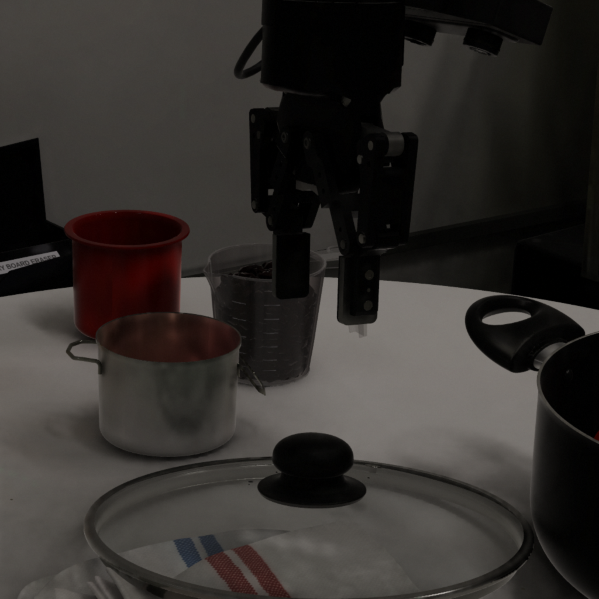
[INFO] depth of the spot at pixel x=578, y=392: 1.087 m
[INFO] the steel container @ x=189, y=381 z distance from camera: 1.126 m
[INFO] camera range to the spot at pixel x=20, y=281: 1.717 m
[INFO] further back: the spot at pixel x=1, y=431 or the spot at pixel x=55, y=254: The spot at pixel x=55, y=254
[INFO] camera proximity the spot at pixel x=595, y=467 vs the spot at pixel x=575, y=295: The spot at pixel x=595, y=467
[INFO] lens-to-spot at pixel x=145, y=378 distance: 1.123 m
